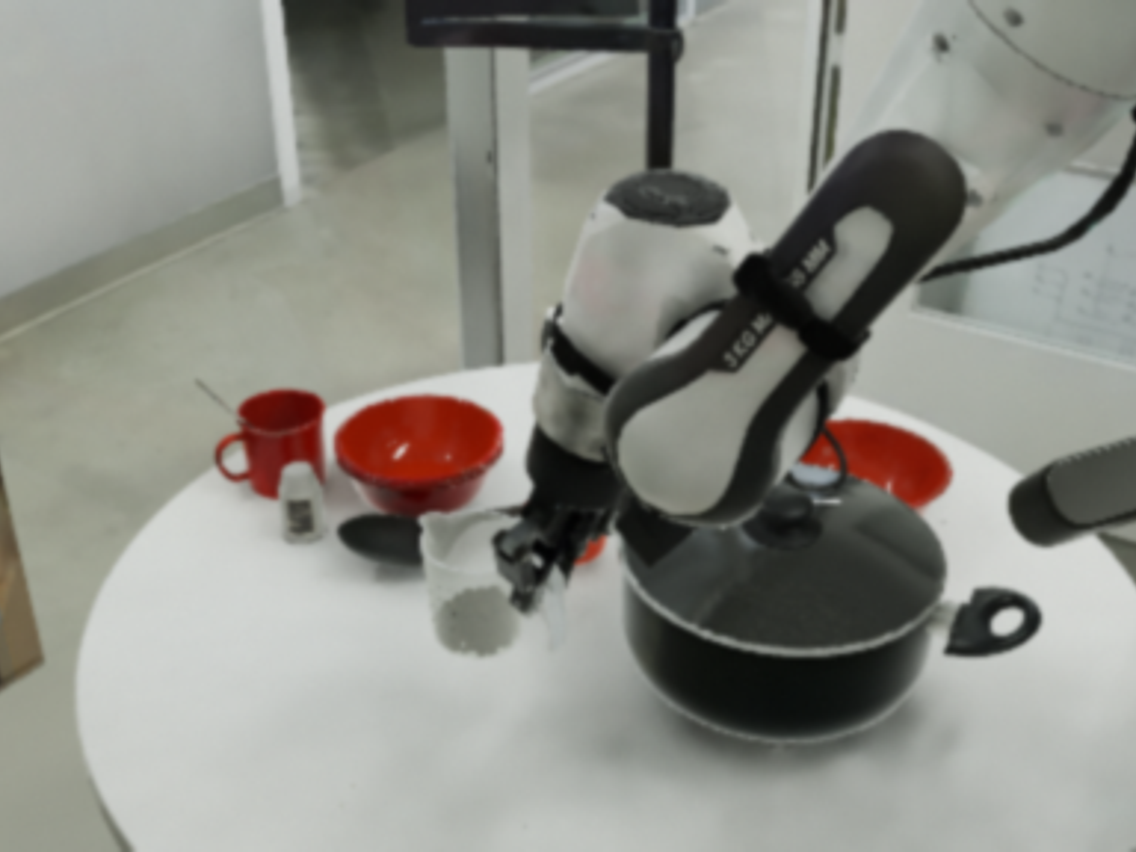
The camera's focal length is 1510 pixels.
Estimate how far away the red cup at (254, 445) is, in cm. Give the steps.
Physical size ≈ 10.6 cm
Opposite edges: (215, 445), (325, 445)
Size in pixels = 325 - 215 = 110 px
Depth = focal length × physical size / size in pixels = 1510 × 10.6 / 110 = 145.5 cm
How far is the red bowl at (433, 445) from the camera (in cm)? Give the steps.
Physical size ≈ 16.2 cm
Opposite edges: (334, 437), (502, 437)
Size in pixels = 502 - 334 = 168 px
Depth = focal length × physical size / size in pixels = 1510 × 16.2 / 168 = 145.6 cm
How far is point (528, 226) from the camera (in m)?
1.958
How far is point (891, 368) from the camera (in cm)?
272.3
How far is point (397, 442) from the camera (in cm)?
151.4
